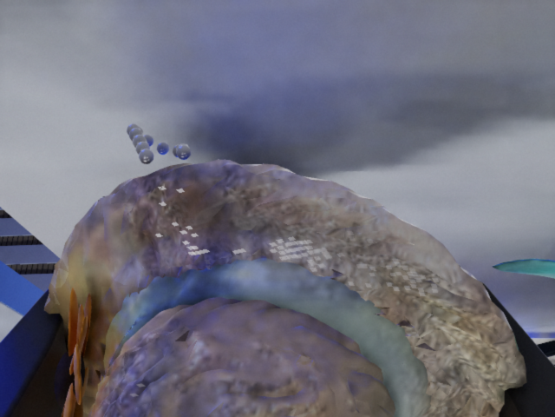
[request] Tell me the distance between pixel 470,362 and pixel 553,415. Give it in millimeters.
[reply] Approximately 13 mm.
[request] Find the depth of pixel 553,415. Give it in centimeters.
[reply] Approximately 8.0 cm.
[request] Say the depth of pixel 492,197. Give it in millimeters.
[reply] Approximately 149 mm.
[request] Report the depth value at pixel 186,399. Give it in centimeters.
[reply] Approximately 6.7 cm.
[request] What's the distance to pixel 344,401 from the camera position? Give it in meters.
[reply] Approximately 0.072 m.
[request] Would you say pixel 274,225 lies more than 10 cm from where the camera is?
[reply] No.
